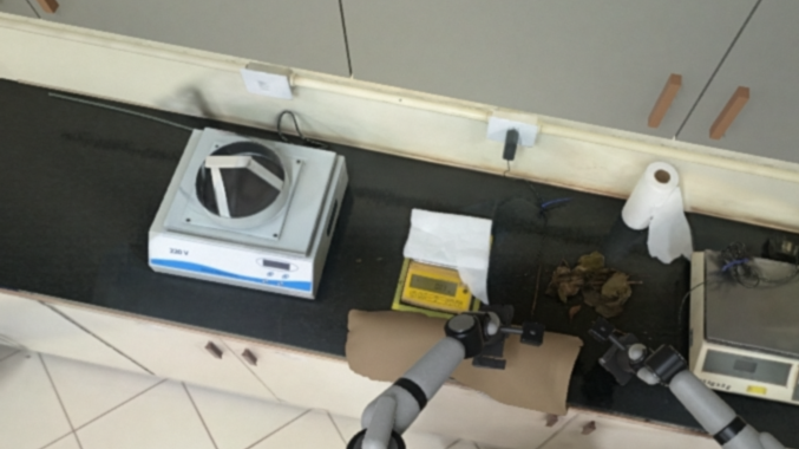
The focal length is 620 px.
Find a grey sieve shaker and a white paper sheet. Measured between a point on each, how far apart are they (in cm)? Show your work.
Grey sieve shaker: pixel (236, 187), depth ≈ 145.8 cm
White paper sheet: pixel (457, 245), depth ≈ 148.9 cm
Difference in the image plane ≈ 53.8 cm
Depth difference = 148.9 − 145.8 = 3.1 cm
Distance = √(difference in the image plane² + depth difference²) = √(53.8² + 3.1²) = 53.9 cm
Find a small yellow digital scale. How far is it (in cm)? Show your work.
Position in the image: (431, 281)
Edges: (406, 280), (471, 293)
Apparent size = √((471 − 406)² + (293 − 280)²) = 66 px
Physical size ≈ 16.2 cm
Distance = focal length × physical size / apparent size = 620 × 16.2 / 66 = 152.2 cm
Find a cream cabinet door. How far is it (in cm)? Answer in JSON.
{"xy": [156, 343], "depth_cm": 175.6}
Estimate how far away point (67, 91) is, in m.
1.705
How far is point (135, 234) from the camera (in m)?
1.547
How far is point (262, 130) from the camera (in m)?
1.685
